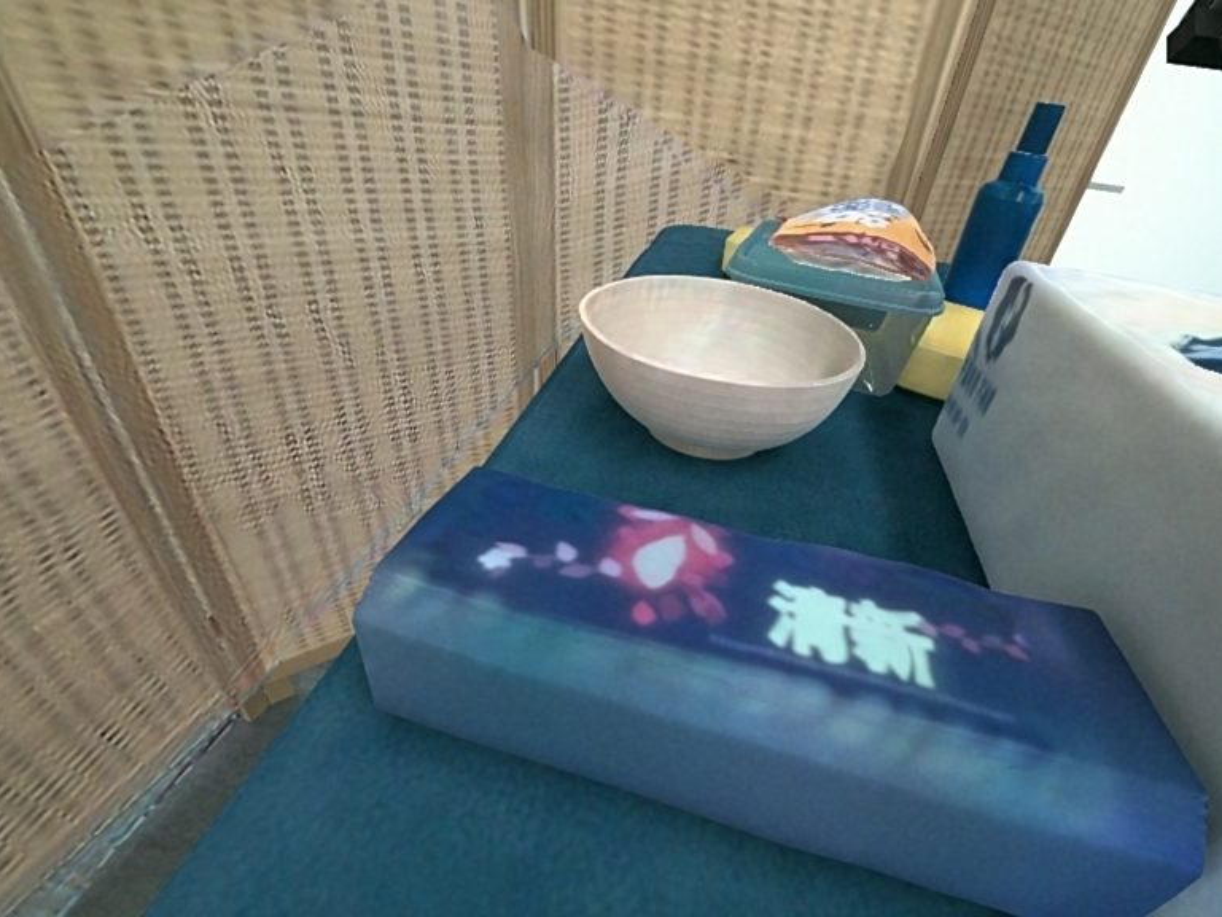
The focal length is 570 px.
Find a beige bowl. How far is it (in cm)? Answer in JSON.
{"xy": [770, 376], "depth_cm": 28.4}
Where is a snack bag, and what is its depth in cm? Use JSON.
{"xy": [866, 234], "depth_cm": 28.7}
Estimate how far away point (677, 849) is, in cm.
12.2
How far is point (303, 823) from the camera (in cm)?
11.8
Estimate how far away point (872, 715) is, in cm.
10.6
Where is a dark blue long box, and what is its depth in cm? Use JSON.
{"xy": [982, 744], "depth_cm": 10.4}
